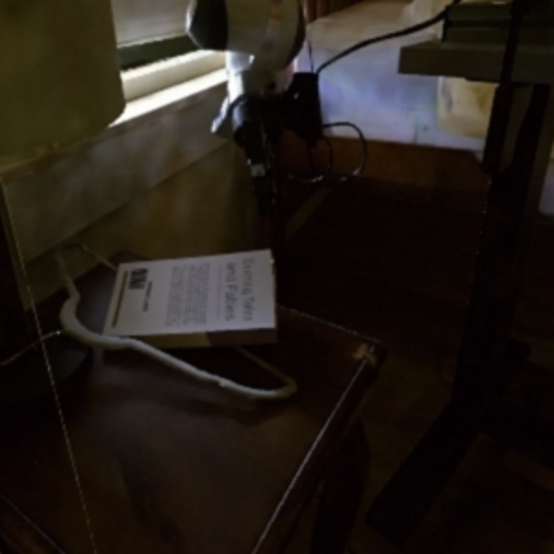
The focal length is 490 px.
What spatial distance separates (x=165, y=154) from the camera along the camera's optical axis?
0.947 meters

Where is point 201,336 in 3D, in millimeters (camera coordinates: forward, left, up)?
(548, 87, -62)

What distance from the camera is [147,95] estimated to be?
929mm

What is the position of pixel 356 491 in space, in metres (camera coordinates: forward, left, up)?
(0.665, -0.089, -0.253)

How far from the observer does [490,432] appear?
98.4cm

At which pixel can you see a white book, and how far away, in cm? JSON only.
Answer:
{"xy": [234, 291], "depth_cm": 57.3}

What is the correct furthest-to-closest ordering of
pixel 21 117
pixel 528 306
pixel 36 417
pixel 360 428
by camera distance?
pixel 528 306
pixel 360 428
pixel 36 417
pixel 21 117

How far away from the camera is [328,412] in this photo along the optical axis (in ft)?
1.637

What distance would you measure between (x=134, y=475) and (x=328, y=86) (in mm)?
962

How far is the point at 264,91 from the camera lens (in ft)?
2.356

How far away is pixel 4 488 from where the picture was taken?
41.0 centimetres

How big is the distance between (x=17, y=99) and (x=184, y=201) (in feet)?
2.673

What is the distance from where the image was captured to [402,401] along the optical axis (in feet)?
4.014

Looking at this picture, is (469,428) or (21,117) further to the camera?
(469,428)

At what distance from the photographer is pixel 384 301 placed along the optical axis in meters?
1.540

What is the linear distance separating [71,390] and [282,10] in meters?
0.579

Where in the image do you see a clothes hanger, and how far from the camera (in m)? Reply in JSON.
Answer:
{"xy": [75, 328], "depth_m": 0.529}

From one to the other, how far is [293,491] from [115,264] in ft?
1.367

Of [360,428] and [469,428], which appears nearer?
[360,428]
